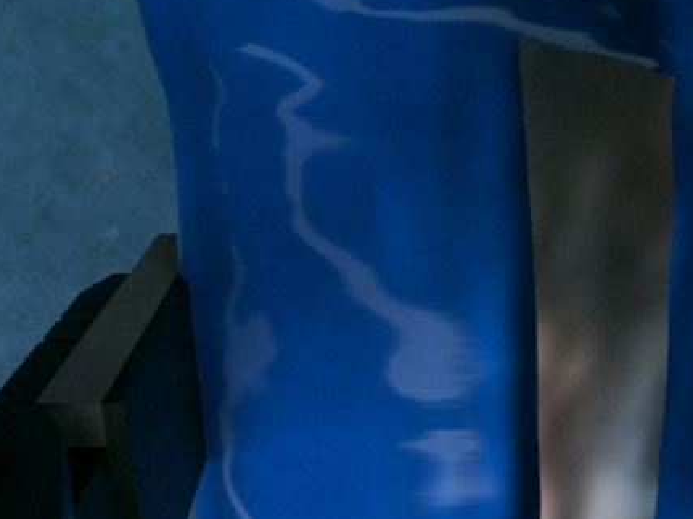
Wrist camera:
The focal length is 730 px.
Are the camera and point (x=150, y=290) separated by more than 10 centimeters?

No

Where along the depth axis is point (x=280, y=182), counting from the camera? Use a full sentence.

The estimated depth of point (x=280, y=182) from the camera is 6.5 centimeters.

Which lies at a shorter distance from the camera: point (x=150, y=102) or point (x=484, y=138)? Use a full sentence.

Of the two, point (x=150, y=102) and point (x=484, y=138), the one nearest the camera is point (x=484, y=138).

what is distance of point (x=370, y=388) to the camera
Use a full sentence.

As far as I can tell, point (x=370, y=388) is 7.3 centimeters from the camera.

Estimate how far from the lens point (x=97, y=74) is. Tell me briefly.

The z-distance from the camera to point (x=97, y=74) is 17.4 centimeters.

